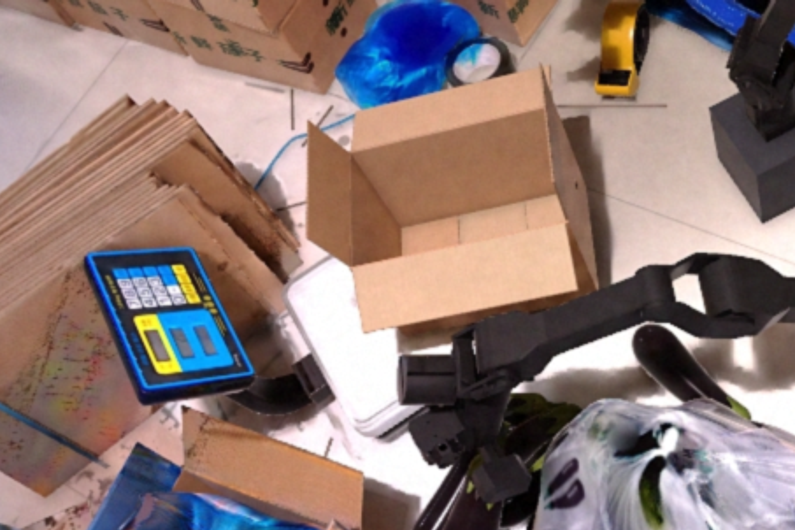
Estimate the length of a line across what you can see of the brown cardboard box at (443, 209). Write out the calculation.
Real span ≈ 38.2 cm
Opposite edges: (312, 243), (582, 175)
Span in pixels = √((582 - 312)² + (243 - 175)²) = 278 px
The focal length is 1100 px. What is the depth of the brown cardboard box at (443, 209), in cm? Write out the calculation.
Distance = focal length · real span / span in pixels = 1100 · 38.2 / 278 = 151.2 cm
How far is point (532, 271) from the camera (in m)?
1.364
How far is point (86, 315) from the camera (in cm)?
149.4
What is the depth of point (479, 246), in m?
1.376
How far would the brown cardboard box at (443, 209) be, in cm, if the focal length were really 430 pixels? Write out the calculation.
Distance = focal length · real span / span in pixels = 430 · 38.2 / 278 = 59.1 cm
